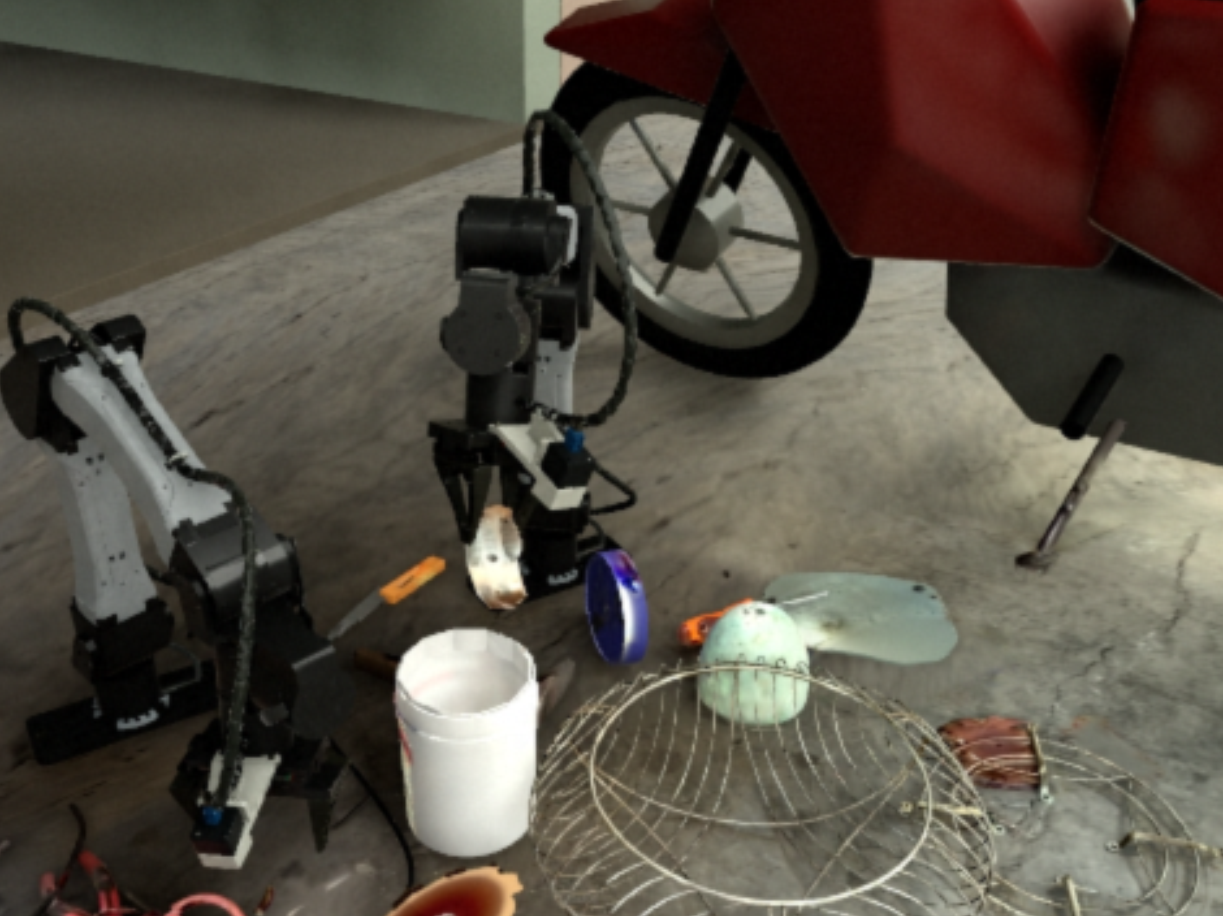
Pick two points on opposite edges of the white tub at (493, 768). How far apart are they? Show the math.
Physical size: about 20.1 cm
Edges: (467, 629), (467, 856)
Apparent size = 856 - 629 = 227 px
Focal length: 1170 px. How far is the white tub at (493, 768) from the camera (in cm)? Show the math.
Distance from the camera = focal length * physical size / apparent size = 1170 * 20.1 / 227 = 103.6 cm
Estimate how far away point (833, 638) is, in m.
1.310
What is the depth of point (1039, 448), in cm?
170.4
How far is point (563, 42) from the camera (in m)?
1.600
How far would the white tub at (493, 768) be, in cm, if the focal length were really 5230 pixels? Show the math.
Distance from the camera = focal length * physical size / apparent size = 5230 * 20.1 / 227 = 463.1 cm
